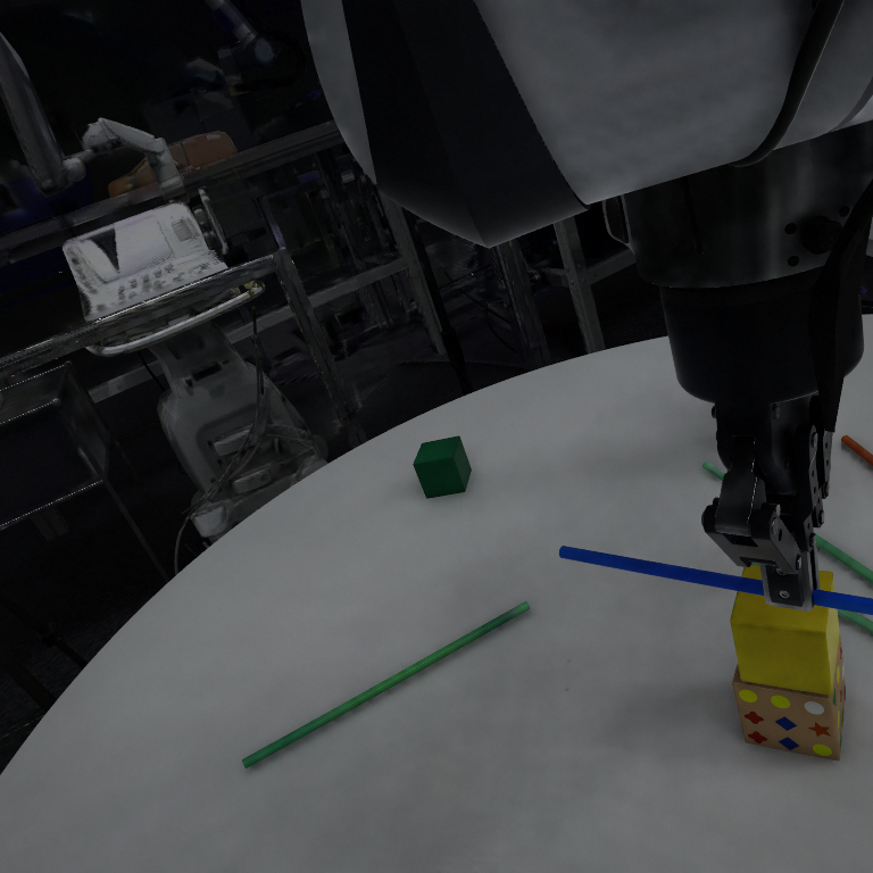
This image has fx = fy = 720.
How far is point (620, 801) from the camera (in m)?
0.45
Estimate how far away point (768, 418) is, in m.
0.28
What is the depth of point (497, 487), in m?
0.82
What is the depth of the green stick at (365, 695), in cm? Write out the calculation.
Physical span ≈ 25.8 cm
Edges: (243, 764), (528, 605)
Apparent span = √((528 - 243)² + (764 - 605)²) = 326 px
Distance from the camera = focal length · physical span / apparent span = 720 · 25.8 / 326 = 57.0 cm
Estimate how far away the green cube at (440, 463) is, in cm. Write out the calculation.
Physical span ≈ 6.7 cm
Edges: (436, 440), (447, 494)
Apparent span = √((447 - 436)² + (494 - 440)²) = 55 px
Distance from the camera = focal length · physical span / apparent span = 720 · 6.7 / 55 = 87.7 cm
